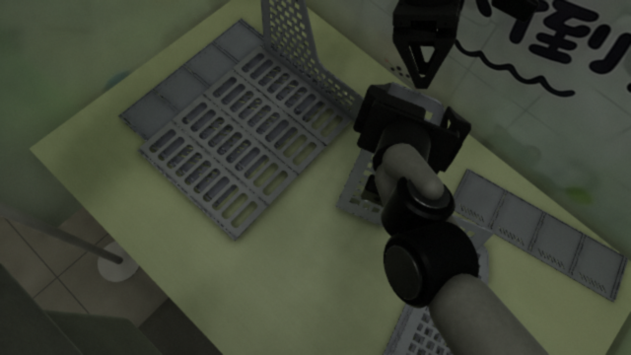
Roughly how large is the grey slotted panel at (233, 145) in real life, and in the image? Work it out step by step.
Real size ≈ 31.8 cm
Edges: (185, 196), (299, 78)
Apparent size = √((299 − 185)² + (196 − 78)²) = 164 px
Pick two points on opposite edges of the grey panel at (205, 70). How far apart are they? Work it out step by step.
Real size ≈ 32.2 cm
Edges: (132, 129), (256, 30)
Apparent size = √((256 − 132)² + (129 − 30)²) = 159 px
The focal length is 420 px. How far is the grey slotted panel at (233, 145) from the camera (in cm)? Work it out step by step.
Distance from the camera = focal length × real size / apparent size = 420 × 31.8 / 164 = 81.4 cm
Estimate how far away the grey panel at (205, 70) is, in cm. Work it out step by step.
Distance from the camera = focal length × real size / apparent size = 420 × 32.2 / 159 = 85.1 cm
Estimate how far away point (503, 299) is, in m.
0.715
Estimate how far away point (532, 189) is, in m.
0.791
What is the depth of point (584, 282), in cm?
73.2
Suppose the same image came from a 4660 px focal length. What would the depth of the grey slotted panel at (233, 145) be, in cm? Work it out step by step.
Distance from the camera = focal length × real size / apparent size = 4660 × 31.8 / 164 = 903.6 cm
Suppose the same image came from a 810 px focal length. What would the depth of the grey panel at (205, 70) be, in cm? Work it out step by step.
Distance from the camera = focal length × real size / apparent size = 810 × 32.2 / 159 = 164.0 cm
